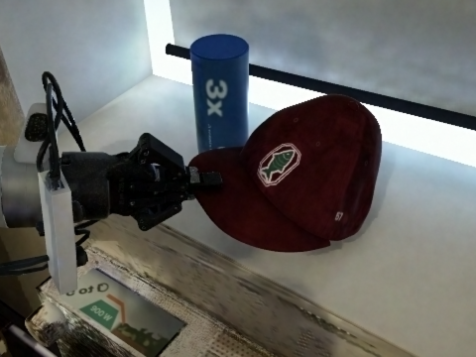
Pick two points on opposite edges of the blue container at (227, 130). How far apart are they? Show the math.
Actual size ~ 7.4 cm
Edge pixels: (194, 102), (248, 100)
Size in pixels = sqrt((248 - 194)**2 + (102 - 100)**2) = 54 px
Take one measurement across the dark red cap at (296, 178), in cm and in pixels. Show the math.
Actual size ~ 16.8 cm
Edge pixels: (265, 120), (330, 240)
Size in pixels = sqrt((330 - 265)**2 + (240 - 120)**2) = 136 px
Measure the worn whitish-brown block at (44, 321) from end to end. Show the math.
Actual size ~ 5.9 cm
Edge pixels: (34, 311), (60, 337)
Size in pixels = sqrt((60 - 34)**2 + (337 - 311)**2) = 37 px
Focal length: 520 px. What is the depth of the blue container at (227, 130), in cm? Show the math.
Depth = focal length * actual size / size in pixels = 520 * 7.4 / 54 = 71.3 cm
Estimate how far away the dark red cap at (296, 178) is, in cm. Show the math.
Depth = focal length * actual size / size in pixels = 520 * 16.8 / 136 = 64.2 cm
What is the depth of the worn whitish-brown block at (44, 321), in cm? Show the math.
Depth = focal length * actual size / size in pixels = 520 * 5.9 / 37 = 82.9 cm
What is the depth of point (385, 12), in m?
0.787
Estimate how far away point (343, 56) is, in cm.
87.3
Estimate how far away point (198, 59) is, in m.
0.658
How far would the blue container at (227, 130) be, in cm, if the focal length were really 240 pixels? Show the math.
Depth = focal length * actual size / size in pixels = 240 * 7.4 / 54 = 32.9 cm
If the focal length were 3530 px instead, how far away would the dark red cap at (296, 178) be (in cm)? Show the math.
Depth = focal length * actual size / size in pixels = 3530 * 16.8 / 136 = 436.1 cm
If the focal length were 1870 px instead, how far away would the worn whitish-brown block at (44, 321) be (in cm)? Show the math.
Depth = focal length * actual size / size in pixels = 1870 * 5.9 / 37 = 298.2 cm
